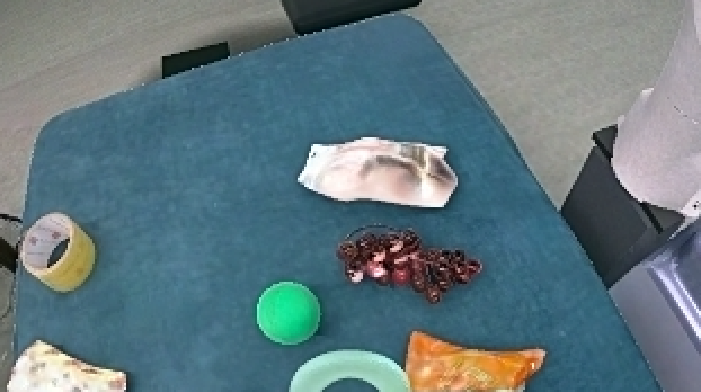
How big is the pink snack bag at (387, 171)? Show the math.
Real size ≈ 18.0 cm
Endpoints: (306, 164), (454, 177)
Size in the image = √((454 − 306)² + (177 − 164)²) = 149 px
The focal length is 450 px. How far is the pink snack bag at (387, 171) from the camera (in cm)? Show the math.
Distance from the camera = focal length × real size / size in the image = 450 × 18.0 / 149 = 54.4 cm
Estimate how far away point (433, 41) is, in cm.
72.5
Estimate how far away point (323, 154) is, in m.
0.553
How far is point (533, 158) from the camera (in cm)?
146.6
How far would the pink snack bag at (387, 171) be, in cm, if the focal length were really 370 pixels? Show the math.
Distance from the camera = focal length × real size / size in the image = 370 × 18.0 / 149 = 44.7 cm
